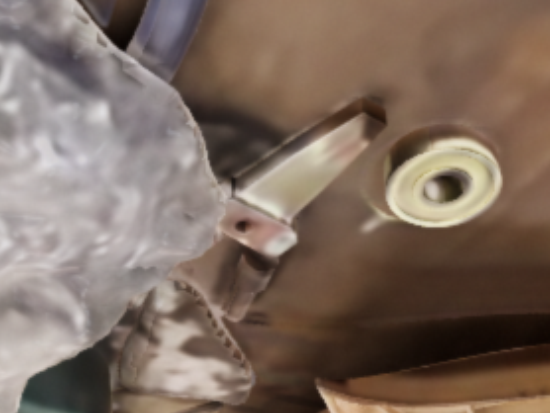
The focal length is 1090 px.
How far into the scene is the small cream bearing at (467,155), counting from the camera?
30.3 centimetres
Checking: how far is the point at (192,143) from my camera right now?
27.8 centimetres
Report the point-to-point distance between the small cream bearing at (467,155) and the point at (204,240).
7.6 centimetres
Would you say the point at (66,18) lies more than 60 centimetres from where the camera is?
No
In the actual world, the point at (66,18) is how far from the point at (240,182)?
8.3 centimetres
